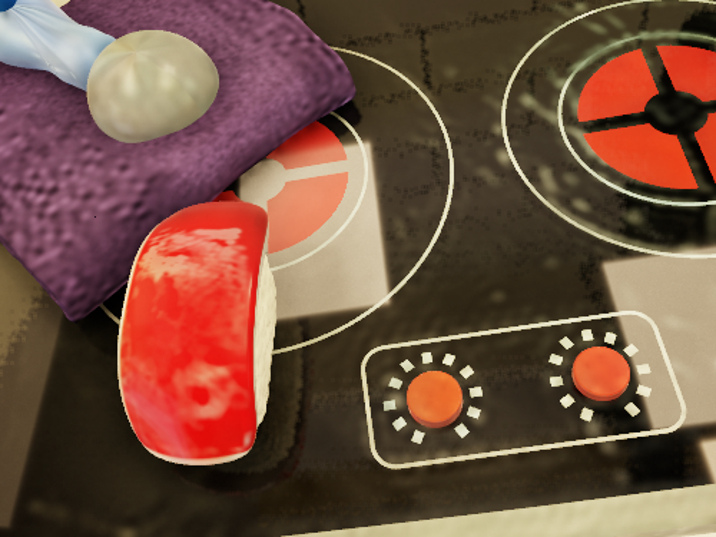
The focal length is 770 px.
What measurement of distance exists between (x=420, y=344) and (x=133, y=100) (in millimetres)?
100

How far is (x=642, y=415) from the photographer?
16.4cm

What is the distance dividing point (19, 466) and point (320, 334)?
7.6cm

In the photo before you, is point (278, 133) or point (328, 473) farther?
point (278, 133)

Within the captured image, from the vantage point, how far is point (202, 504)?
0.552 feet

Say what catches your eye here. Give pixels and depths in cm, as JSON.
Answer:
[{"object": "toy food", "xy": [199, 264], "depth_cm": 16.3}, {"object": "spoon", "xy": [155, 102], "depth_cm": 20.5}]

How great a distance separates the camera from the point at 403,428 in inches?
6.72

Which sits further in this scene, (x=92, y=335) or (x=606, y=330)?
(x=92, y=335)

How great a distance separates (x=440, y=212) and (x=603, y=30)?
79 mm

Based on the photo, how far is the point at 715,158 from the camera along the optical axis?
196mm

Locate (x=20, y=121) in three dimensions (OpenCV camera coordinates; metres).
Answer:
(-0.098, -0.043, 0.223)

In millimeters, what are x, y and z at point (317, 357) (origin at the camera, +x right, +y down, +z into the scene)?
(-10, 21, 183)

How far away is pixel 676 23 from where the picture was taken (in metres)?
0.223

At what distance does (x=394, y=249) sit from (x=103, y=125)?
87 millimetres

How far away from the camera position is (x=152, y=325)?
158mm

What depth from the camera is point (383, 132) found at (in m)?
0.218

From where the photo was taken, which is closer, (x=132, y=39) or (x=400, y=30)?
(x=132, y=39)

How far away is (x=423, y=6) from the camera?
9.58 inches
